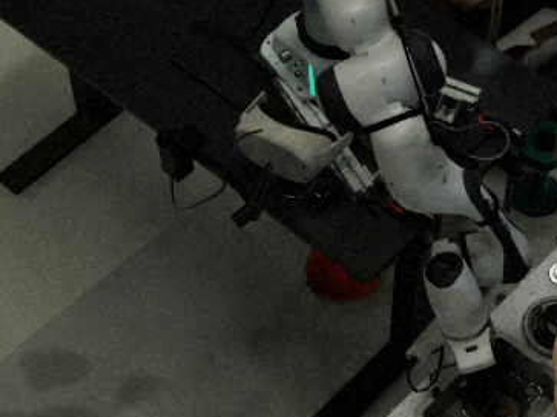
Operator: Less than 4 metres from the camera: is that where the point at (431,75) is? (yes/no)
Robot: Yes.
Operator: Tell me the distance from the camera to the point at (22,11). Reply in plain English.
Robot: About 3.16 metres.
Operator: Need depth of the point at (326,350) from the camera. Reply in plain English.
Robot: Depth: 3.49 metres.
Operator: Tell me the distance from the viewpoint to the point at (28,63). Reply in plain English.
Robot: It's 4.01 metres away.
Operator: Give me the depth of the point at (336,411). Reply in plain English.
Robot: 3.36 metres.
